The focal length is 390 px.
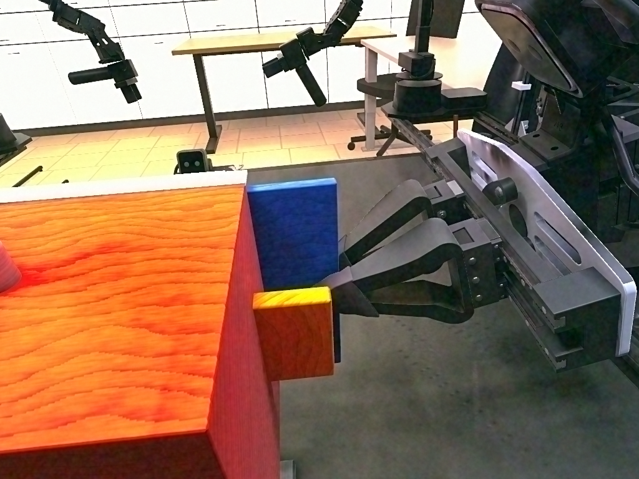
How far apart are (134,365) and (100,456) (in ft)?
0.063

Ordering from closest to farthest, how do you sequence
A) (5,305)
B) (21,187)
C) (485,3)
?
(5,305), (485,3), (21,187)

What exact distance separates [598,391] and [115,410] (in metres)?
0.353

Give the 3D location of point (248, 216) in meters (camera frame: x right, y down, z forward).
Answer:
(-0.031, -0.010, 0.170)

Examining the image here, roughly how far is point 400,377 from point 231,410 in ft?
0.827

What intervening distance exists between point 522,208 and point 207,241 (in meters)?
0.145

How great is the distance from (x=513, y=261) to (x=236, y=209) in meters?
0.113

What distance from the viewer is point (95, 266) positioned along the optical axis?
0.414ft

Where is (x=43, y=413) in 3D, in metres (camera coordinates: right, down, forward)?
(-0.059, 0.037, 0.084)

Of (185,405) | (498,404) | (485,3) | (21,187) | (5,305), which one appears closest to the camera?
(185,405)

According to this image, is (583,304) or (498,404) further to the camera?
(498,404)

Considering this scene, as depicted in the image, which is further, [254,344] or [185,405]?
[254,344]

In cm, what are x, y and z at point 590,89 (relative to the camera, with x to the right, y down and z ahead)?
(9.8, -5.4, 14.2)

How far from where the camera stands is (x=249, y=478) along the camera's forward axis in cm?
11.9

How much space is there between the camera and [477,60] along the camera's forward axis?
67.72 inches

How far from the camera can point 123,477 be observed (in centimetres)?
8.7

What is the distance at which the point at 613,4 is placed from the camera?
10.5 cm

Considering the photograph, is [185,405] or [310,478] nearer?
[185,405]

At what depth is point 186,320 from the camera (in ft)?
0.343

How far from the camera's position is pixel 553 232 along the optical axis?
16.9 cm

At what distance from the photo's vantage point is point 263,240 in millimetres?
188

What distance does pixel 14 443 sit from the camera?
0.079 m

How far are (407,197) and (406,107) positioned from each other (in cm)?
74.3
